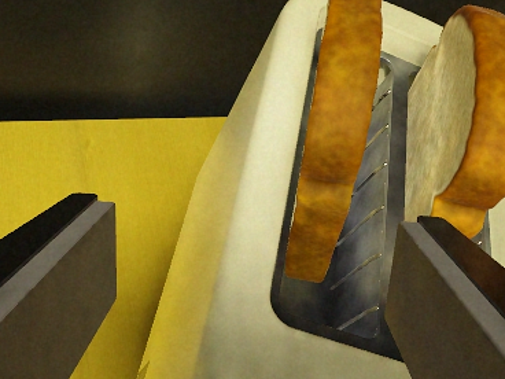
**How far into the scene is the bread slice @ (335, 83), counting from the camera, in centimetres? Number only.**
14.6

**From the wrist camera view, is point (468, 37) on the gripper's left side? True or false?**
False.

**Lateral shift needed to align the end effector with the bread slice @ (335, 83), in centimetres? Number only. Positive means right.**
2.1

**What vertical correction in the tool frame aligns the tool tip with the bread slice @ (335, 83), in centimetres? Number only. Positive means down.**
-2.4

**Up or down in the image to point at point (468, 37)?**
up

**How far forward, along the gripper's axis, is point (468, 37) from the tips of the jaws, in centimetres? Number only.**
10.8

